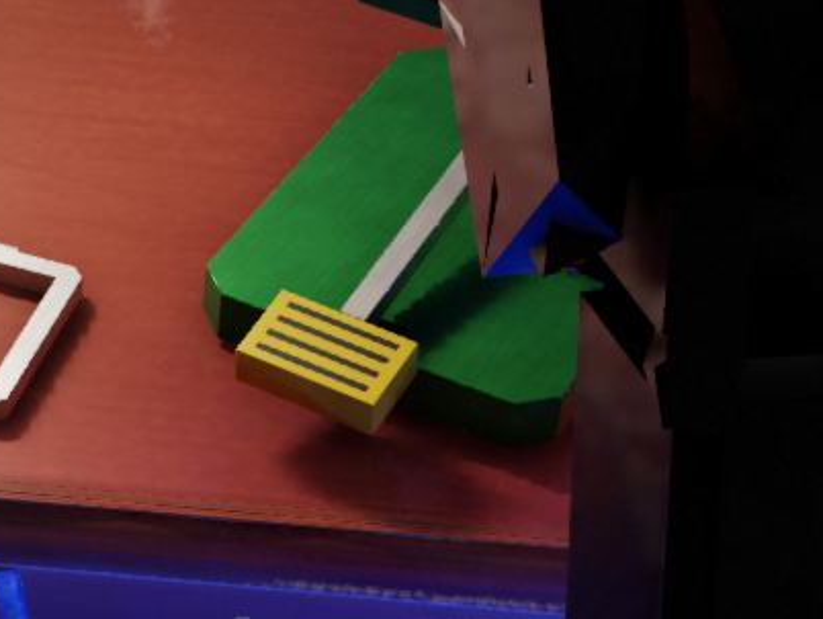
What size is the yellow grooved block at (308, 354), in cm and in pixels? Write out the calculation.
True size ≈ 4.5 cm
Endpoints: (249, 331), (403, 392)
Apparent size = sqrt((403 - 249)^2 + (392 - 331)^2) = 166 px
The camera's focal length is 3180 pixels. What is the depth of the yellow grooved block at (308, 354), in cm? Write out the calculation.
Distance = focal length * true size / apparent size = 3180 * 4.5 / 166 = 86.2 cm
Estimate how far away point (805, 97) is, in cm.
36.9
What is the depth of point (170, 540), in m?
0.85
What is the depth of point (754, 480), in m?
0.39
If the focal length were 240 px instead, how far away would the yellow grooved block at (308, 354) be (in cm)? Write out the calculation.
Distance = focal length * true size / apparent size = 240 * 4.5 / 166 = 6.5 cm
